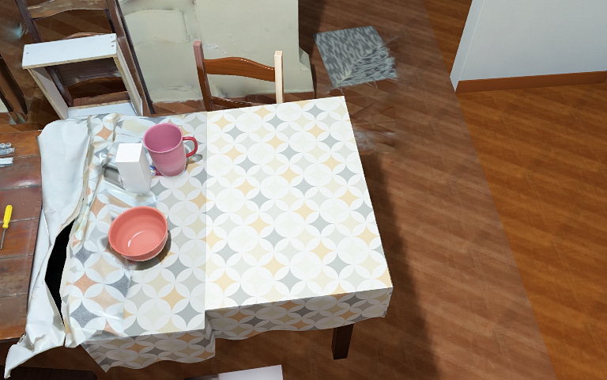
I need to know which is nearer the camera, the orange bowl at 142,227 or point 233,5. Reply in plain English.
The nearer one is the orange bowl at 142,227.

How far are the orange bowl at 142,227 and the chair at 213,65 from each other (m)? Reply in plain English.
Roughly 0.73 meters.

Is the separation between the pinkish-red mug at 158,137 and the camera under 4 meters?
Yes.

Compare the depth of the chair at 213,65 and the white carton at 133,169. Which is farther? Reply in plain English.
The chair is more distant.

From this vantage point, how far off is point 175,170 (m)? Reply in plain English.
I'd say 1.76 meters.

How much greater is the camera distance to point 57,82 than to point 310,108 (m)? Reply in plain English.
0.34 meters more distance.

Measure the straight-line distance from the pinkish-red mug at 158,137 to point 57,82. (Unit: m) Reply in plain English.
About 0.85 meters.

